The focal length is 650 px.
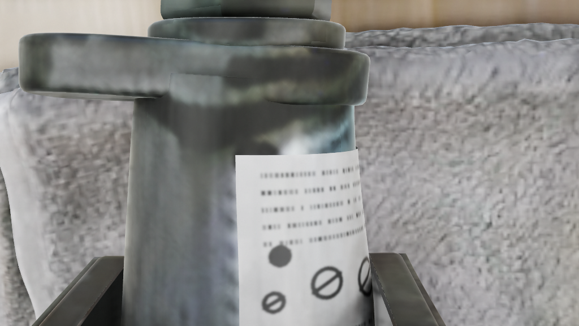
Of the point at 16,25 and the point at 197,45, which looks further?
the point at 16,25

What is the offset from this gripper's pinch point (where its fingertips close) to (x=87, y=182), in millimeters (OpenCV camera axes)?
(-40, -21, 32)

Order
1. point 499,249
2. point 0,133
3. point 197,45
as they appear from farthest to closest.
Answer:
point 499,249
point 0,133
point 197,45

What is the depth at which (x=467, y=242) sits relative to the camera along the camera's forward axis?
16.7 cm

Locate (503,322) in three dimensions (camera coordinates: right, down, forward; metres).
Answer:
(0.056, 0.041, 0.169)

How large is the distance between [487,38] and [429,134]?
0.03 m

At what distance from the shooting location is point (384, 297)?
0.10 meters

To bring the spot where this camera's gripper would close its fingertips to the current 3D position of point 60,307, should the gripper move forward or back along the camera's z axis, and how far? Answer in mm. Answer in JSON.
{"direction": "back", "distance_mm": 28}

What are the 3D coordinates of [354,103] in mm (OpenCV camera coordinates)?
(10, -9, 99)

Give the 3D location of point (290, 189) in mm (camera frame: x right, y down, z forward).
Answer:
(0, 4, 92)

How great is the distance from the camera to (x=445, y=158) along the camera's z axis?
0.526 feet

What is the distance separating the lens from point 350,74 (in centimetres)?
9.5

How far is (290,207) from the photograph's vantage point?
9.2cm

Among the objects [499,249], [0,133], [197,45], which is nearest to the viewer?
[197,45]

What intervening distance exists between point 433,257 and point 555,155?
3.9 centimetres

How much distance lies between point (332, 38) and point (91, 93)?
3.5 centimetres

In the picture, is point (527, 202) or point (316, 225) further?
point (527, 202)

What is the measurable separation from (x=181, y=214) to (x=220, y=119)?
0.047 ft

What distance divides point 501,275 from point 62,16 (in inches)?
5.30

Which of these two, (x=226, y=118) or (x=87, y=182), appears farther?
(x=87, y=182)

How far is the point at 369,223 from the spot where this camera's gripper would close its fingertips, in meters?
0.05

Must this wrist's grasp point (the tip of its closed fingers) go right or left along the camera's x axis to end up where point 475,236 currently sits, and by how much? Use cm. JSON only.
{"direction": "right", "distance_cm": 5.5}

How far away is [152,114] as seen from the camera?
0.09 metres

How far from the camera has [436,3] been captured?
0.17 metres

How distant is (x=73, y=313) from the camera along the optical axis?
9.1 centimetres

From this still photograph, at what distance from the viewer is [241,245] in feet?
0.29

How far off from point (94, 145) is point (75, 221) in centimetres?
2.1
